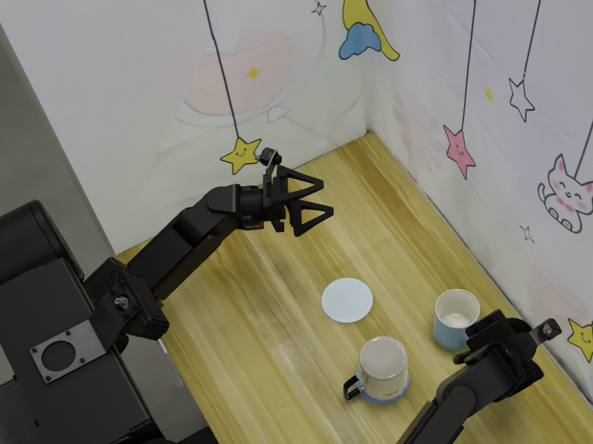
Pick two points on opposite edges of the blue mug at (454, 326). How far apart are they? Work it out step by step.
Real span ≈ 11.8 cm
Edges: (450, 349), (461, 289)
Span in pixels = √((461 − 450)² + (349 − 289)²) = 61 px
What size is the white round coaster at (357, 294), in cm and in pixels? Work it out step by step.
Real span ≈ 10.0 cm
Edges: (320, 300), (373, 300)
Span in pixels = 373 − 320 = 53 px
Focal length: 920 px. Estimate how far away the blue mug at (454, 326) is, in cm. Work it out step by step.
Depth = focal length × real span / span in pixels = 920 × 11.8 / 61 = 178.0 cm
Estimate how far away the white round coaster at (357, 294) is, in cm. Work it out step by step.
Depth = focal length × real span / span in pixels = 920 × 10.0 / 53 = 173.6 cm
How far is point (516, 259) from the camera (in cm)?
165.7
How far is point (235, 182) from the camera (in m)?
1.84
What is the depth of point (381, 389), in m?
1.61
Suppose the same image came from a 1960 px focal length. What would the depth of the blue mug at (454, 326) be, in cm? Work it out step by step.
Depth = focal length × real span / span in pixels = 1960 × 11.8 / 61 = 379.1 cm
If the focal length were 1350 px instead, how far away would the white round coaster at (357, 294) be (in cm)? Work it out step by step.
Depth = focal length × real span / span in pixels = 1350 × 10.0 / 53 = 254.7 cm
